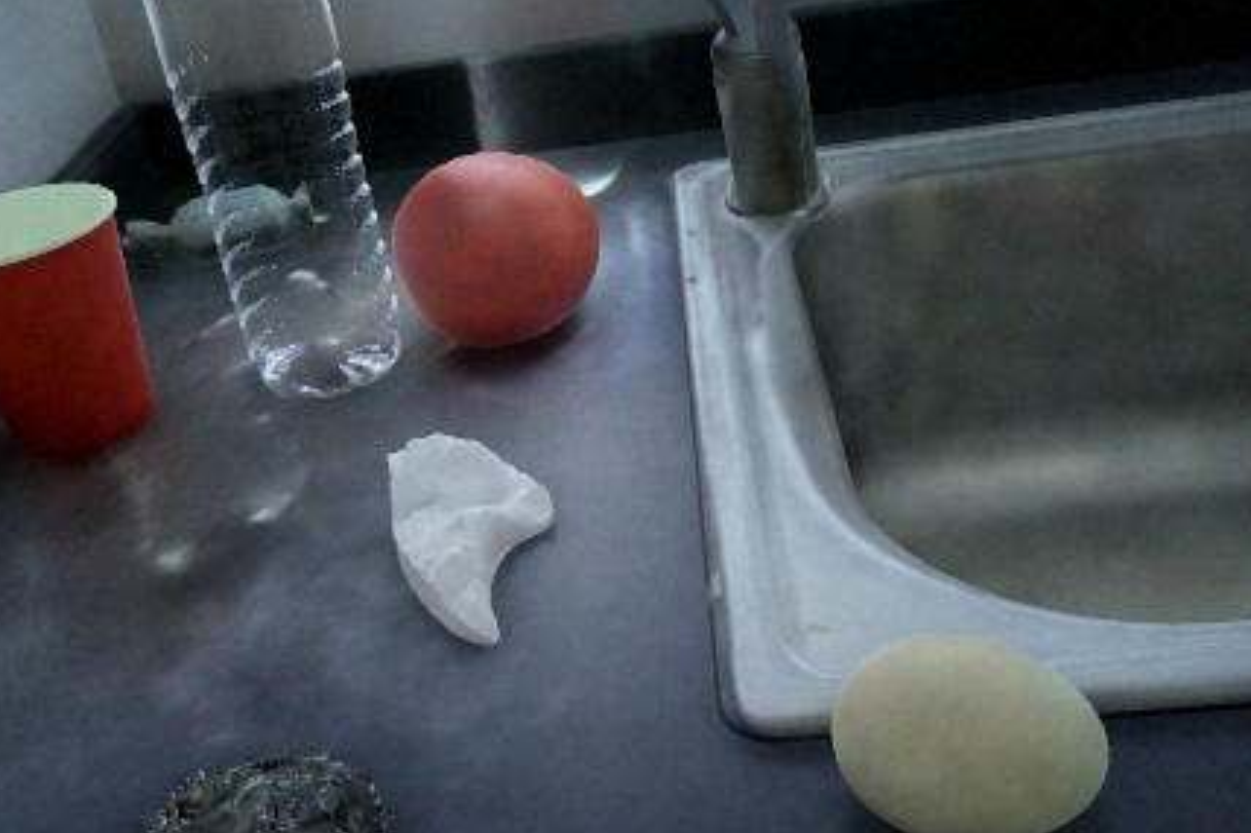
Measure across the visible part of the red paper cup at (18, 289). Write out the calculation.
Physical span ≈ 10.3 cm
Opposite edges: (1, 195), (51, 458)
Span in the image = √((51 − 1)² + (458 − 195)²) = 268 px
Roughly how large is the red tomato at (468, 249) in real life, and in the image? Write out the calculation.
Physical span ≈ 7.8 cm
Opposite edges: (391, 249), (599, 249)
Span in the image = 599 − 391 = 208 px
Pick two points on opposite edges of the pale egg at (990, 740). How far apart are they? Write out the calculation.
Physical span ≈ 5.4 cm
Opposite edges: (833, 740), (1107, 740)
Span in the image = 1107 − 833 = 274 px
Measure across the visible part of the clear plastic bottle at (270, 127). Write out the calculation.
Physical span ≈ 5.8 cm
Opposite edges: (187, 148), (350, 108)
Span in the image = √((350 − 187)² + (148 − 108)²) = 168 px
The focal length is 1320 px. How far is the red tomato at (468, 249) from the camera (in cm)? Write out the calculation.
Distance from the camera = focal length × physical span / span in the image = 1320 × 7.8 / 208 = 49.5 cm
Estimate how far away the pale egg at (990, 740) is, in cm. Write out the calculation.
Distance from the camera = focal length × physical span / span in the image = 1320 × 5.4 / 274 = 26.0 cm
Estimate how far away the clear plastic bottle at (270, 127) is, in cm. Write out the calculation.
Distance from the camera = focal length × physical span / span in the image = 1320 × 5.8 / 168 = 45.6 cm
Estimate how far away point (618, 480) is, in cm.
42.6
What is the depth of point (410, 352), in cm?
52.8
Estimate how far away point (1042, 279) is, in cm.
61.7
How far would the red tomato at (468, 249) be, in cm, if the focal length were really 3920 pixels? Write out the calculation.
Distance from the camera = focal length × physical span / span in the image = 3920 × 7.8 / 208 = 147.0 cm
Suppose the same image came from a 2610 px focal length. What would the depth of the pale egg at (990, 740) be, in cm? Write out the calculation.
Distance from the camera = focal length × physical span / span in the image = 2610 × 5.4 / 274 = 51.4 cm
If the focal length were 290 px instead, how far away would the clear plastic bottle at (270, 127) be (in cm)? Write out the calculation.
Distance from the camera = focal length × physical span / span in the image = 290 × 5.8 / 168 = 10.0 cm
